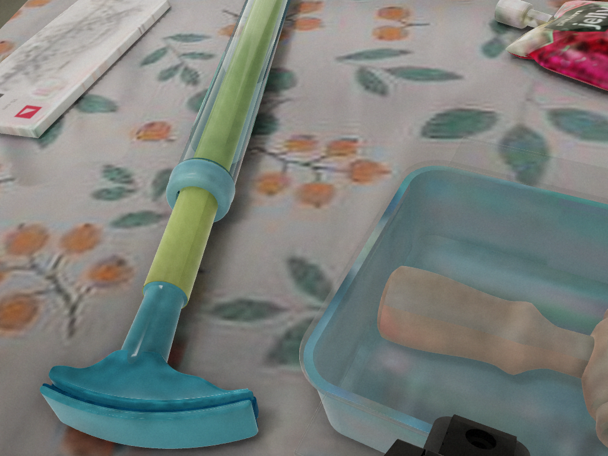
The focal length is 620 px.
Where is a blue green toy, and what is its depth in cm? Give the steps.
Location: (246, 69)
Edges: (204, 96), (257, 113)
Apparent size = sqrt((257 - 204)**2 + (113 - 96)**2) = 56 px
True size ~ 3.0 cm
Distance = focal length * true size / apparent size = 620 * 3.0 / 56 = 33.2 cm
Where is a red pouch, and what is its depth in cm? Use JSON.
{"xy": [566, 46], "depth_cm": 36.8}
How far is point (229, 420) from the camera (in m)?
0.207
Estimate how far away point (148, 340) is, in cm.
22.9
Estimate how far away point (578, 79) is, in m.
0.360
